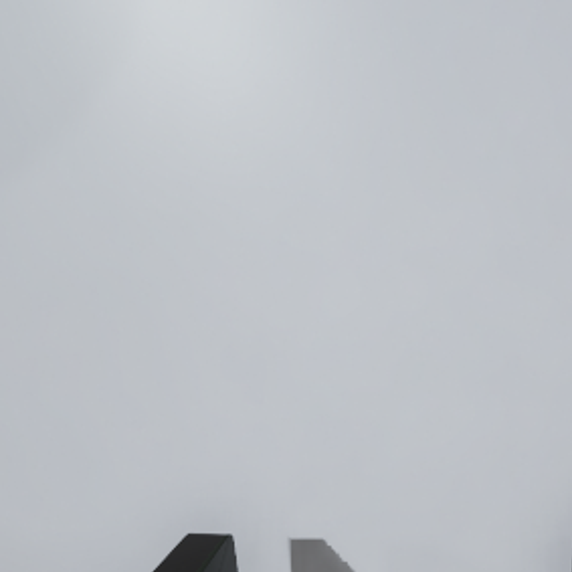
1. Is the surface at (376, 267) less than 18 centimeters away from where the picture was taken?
Yep.
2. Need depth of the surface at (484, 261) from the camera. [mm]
~82 millimeters.
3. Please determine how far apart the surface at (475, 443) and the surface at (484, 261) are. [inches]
~1.4 inches.
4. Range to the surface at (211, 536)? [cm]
~7.3 centimeters.
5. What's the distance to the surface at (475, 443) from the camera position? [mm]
~81 millimeters.
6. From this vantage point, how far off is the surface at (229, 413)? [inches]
~3.8 inches.
